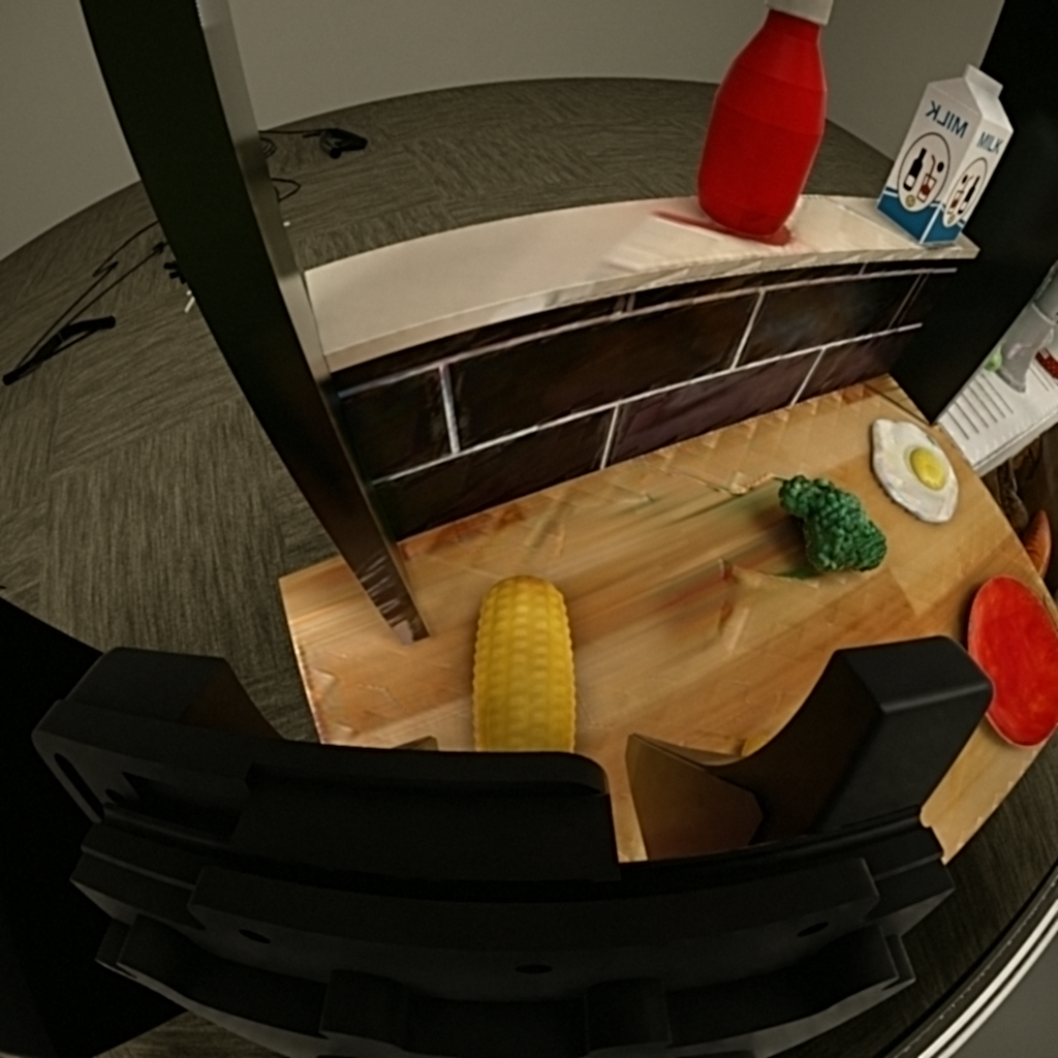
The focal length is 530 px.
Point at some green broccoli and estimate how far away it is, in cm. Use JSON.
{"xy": [834, 542], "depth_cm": 20.0}
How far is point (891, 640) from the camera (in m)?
0.21
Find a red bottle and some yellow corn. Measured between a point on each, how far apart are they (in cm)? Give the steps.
Red bottle: pixel (777, 145), depth ≈ 12.1 cm
Yellow corn: pixel (537, 714), depth ≈ 16.5 cm
Offset in the image plane ≈ 19.3 cm
Depth offset = 16.5 - 12.1 = 4.4 cm
Straight-line distance = √(offset in the image plane² + depth offset²) = √(19.3² + 4.4²) = 19.8 cm
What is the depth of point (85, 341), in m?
1.12
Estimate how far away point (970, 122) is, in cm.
11.7
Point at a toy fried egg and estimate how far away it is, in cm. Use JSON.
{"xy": [932, 485], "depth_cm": 24.3}
